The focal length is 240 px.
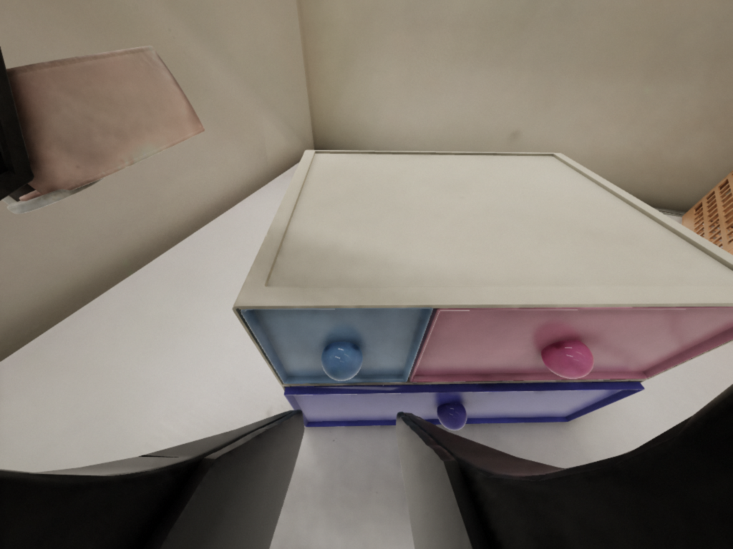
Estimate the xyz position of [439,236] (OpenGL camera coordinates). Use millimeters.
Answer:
(38, 20, -125)

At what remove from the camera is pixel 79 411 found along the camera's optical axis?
20.8cm

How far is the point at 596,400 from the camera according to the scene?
0.175 metres

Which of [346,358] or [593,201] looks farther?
[593,201]

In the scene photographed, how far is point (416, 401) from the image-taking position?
0.168 m

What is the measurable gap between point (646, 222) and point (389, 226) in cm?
14.9

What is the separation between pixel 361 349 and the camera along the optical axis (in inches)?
4.76

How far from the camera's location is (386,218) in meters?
0.136

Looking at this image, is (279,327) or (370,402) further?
(370,402)

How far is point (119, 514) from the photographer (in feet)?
0.103

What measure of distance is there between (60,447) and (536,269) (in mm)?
359

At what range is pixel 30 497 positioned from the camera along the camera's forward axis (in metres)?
0.023

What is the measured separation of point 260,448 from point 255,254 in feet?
1.090

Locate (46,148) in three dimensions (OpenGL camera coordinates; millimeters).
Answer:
(-89, 35, -66)

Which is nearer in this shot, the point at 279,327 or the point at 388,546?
the point at 279,327

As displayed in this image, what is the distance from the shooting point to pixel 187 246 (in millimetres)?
366

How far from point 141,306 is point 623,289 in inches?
16.62
